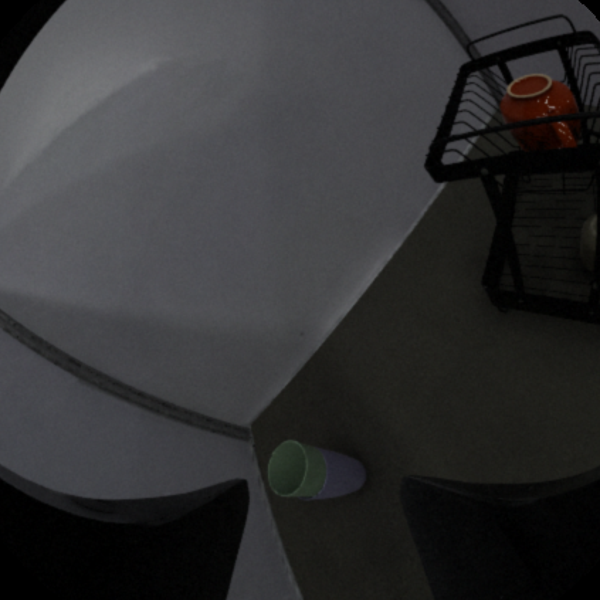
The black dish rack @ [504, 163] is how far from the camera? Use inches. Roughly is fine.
6 inches, roughly.
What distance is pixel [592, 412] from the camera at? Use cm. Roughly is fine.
16 centimetres, roughly.
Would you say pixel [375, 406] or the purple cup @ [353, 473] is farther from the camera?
Pixel [375, 406] is farther.
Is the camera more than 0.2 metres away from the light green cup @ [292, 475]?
Yes
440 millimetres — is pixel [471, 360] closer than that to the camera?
Yes
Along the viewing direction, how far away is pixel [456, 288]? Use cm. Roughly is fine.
I'd say 40 centimetres.
